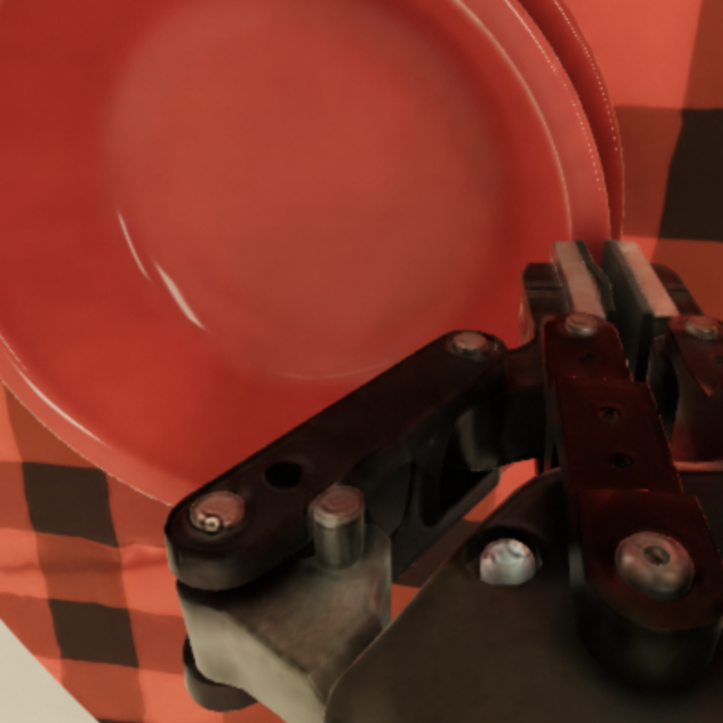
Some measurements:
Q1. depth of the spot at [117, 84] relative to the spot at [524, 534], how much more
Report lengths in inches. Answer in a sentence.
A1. Measured from the camera, the spot at [117, 84] sits behind the spot at [524, 534] by 5.0 in.

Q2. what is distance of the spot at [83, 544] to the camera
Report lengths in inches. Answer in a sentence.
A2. Relative to the camera, the spot at [83, 544] sits at a depth of 14.7 in.

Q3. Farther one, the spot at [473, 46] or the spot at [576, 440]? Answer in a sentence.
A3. Given the spot at [473, 46] and the spot at [576, 440], the farther one from the lens is the spot at [473, 46].

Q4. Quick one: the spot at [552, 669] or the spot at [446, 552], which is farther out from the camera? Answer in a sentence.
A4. Depth comparison of the spot at [446, 552] and the spot at [552, 669]: the farther is the spot at [446, 552].

